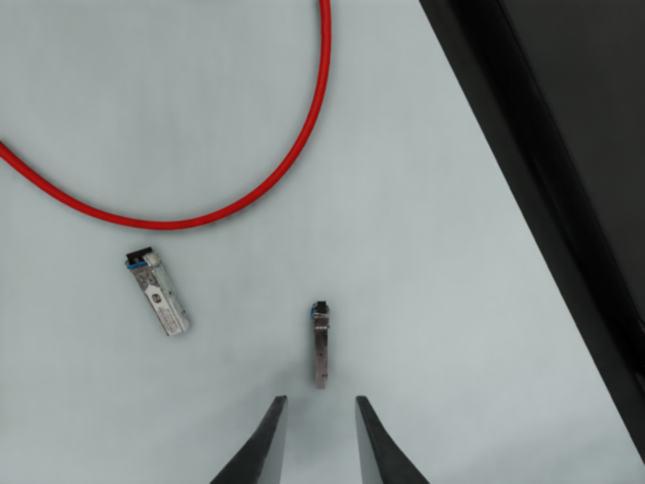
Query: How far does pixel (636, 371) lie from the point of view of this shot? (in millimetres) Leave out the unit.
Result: 181
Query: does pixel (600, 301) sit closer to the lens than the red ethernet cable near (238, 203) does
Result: No.
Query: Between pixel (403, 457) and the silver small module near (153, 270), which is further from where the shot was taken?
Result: silver small module near (153, 270)
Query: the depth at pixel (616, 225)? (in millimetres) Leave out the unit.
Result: 137
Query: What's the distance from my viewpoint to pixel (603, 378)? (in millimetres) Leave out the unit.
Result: 182
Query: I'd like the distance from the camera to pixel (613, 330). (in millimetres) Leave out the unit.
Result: 174
